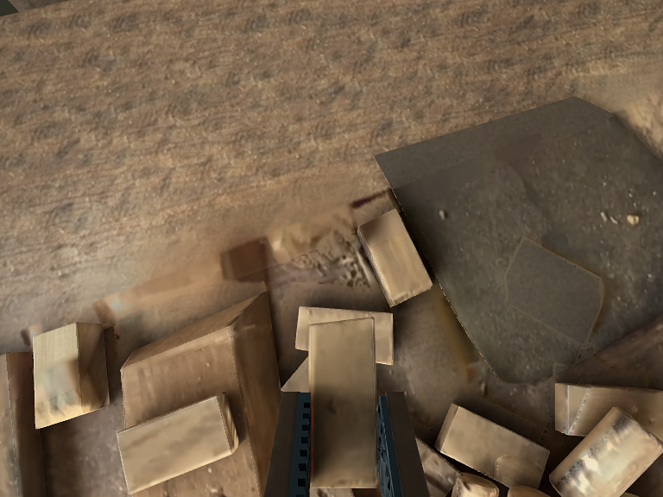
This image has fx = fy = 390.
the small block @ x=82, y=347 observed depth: 0.18 m
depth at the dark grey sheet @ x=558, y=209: 0.22 m
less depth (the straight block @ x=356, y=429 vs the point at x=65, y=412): The straight block @ x=356, y=429
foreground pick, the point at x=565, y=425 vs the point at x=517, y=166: The point at x=565, y=425
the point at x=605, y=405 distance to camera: 0.19 m
